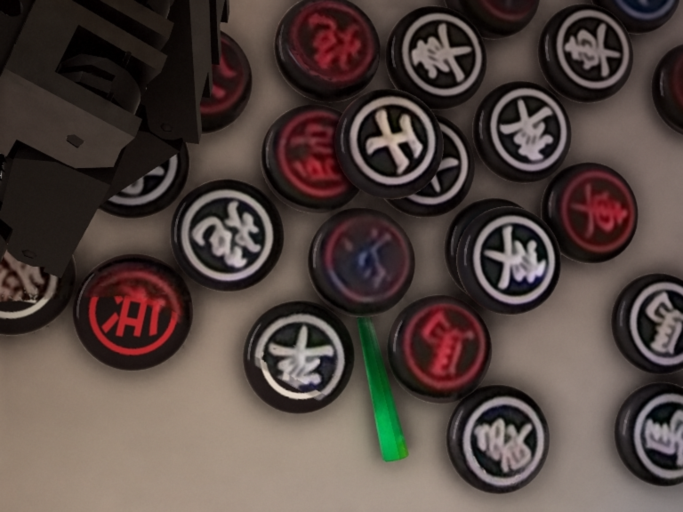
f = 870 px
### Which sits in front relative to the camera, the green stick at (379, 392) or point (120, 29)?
It looks like point (120, 29) is nearer.

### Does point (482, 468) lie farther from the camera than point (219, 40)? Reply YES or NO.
YES

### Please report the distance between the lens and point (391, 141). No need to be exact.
Its depth is about 35 centimeters.

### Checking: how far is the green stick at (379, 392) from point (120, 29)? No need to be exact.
They're about 21 centimeters apart.

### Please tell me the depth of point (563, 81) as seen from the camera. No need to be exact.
Around 38 centimeters.

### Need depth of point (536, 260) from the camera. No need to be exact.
Estimated at 36 centimeters.

